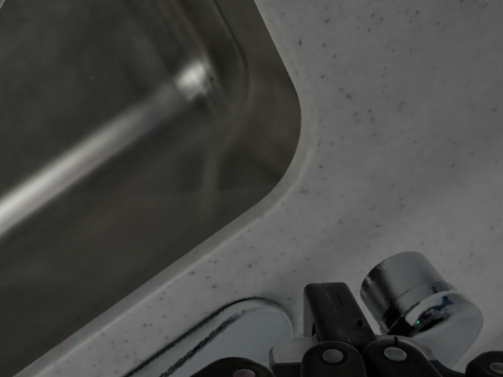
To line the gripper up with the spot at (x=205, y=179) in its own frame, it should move 0.033 m left and 0.015 m down.
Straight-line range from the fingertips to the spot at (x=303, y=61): 0.142 m.
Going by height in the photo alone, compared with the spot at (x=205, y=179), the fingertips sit lower.
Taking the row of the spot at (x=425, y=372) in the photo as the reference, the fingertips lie above it.
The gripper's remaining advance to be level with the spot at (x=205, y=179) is 0.205 m.
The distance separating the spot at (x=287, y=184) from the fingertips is 0.148 m.
